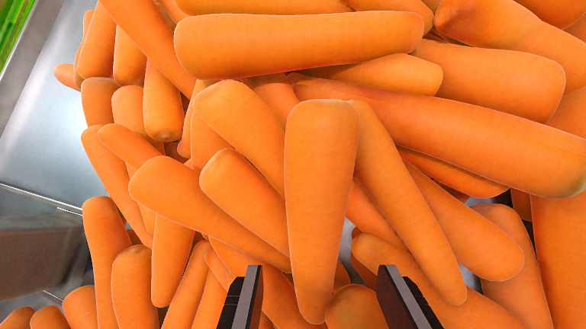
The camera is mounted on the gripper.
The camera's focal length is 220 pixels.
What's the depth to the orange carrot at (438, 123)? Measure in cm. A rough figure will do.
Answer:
15cm
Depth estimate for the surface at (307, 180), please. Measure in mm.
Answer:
138mm
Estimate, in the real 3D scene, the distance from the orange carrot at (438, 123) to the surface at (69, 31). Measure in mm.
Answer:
765mm
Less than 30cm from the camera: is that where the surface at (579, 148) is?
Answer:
Yep
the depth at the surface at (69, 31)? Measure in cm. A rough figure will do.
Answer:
51cm
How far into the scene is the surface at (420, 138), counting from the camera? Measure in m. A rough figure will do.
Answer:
0.15m
